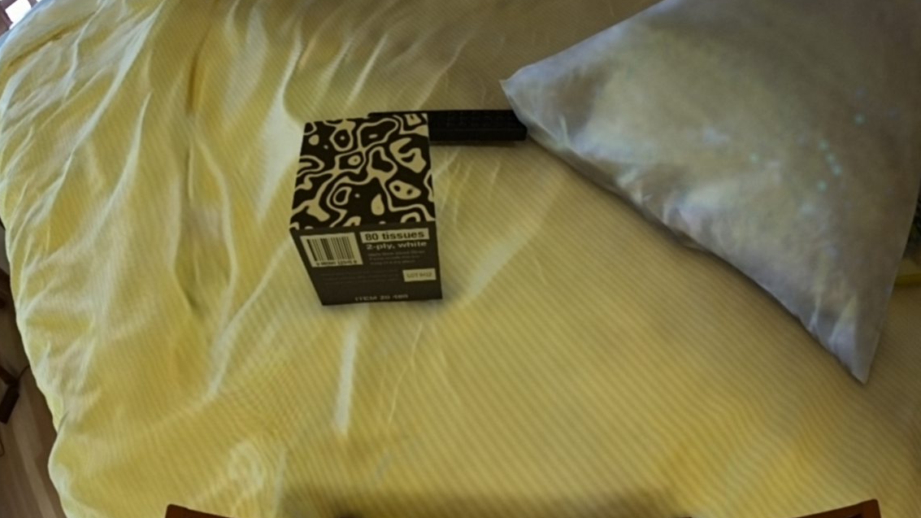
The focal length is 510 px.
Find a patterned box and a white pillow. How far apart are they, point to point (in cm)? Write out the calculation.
Patterned box: at (387, 230), depth ≈ 37.5 cm
White pillow: at (747, 89), depth ≈ 40.6 cm
Gap across the image ≈ 33.1 cm
Depth gap = 40.6 - 37.5 = 3.1 cm
Distance = √(gap across the image² + depth gap²) = √(33.1² + 3.1²) = 33.2 cm
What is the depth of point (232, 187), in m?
0.518
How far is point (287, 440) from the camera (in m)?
0.363
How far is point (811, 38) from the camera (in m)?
0.408
